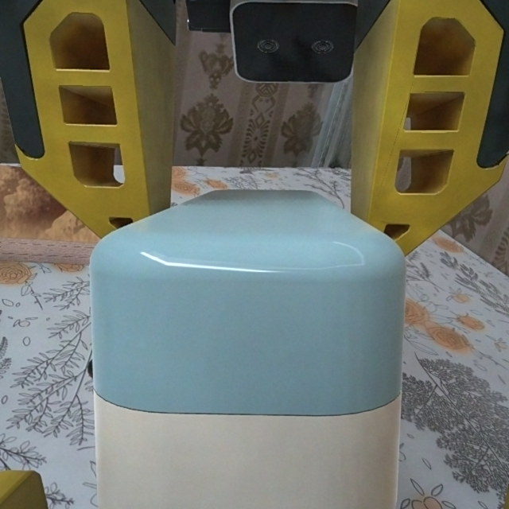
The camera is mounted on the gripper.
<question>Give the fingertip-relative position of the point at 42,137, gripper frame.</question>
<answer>left: 45 mm / up: 44 mm / forward: 48 mm</answer>
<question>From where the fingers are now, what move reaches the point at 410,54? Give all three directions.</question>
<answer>right: 24 mm / up: 59 mm / forward: 47 mm</answer>
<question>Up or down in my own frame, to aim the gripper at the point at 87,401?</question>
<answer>down</answer>
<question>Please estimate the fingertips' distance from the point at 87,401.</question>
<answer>about 242 mm</answer>
